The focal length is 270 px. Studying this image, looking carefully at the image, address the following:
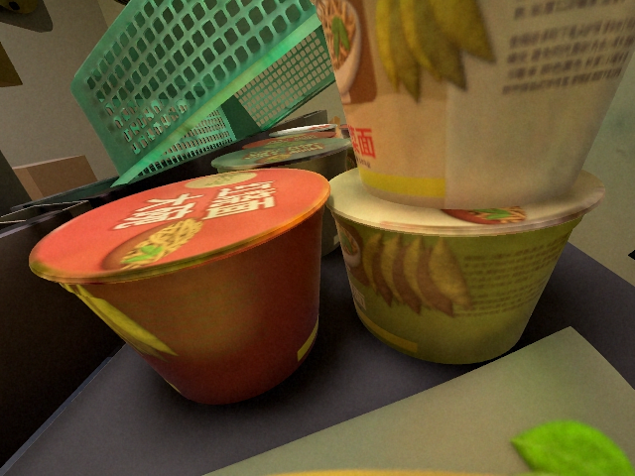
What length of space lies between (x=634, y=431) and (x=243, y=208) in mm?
164

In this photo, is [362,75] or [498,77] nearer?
[498,77]

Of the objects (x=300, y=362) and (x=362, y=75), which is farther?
(x=300, y=362)

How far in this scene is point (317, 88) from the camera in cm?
50.8

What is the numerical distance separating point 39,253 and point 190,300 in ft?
0.232

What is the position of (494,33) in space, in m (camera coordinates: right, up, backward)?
(0.054, 0.063, -0.082)

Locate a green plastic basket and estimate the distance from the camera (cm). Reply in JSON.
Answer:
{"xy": [171, 46], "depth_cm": 27.4}

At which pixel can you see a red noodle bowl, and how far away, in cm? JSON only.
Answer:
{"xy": [174, 300], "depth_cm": 9.9}

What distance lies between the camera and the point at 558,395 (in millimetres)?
104

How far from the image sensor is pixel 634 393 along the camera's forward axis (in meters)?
0.096

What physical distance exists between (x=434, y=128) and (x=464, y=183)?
0.027m

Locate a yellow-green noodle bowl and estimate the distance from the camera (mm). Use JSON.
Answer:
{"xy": [444, 280], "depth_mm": 120}

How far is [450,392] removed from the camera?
0.116 m

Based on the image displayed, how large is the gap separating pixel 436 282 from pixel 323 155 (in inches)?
5.57

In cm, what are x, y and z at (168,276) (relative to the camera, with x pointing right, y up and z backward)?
(-5.1, -1.3, -9.2)

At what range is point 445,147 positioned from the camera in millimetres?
106

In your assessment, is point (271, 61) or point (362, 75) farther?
point (271, 61)

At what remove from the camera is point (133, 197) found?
178mm

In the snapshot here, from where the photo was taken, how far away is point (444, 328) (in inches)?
5.38

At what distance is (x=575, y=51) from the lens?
84 mm
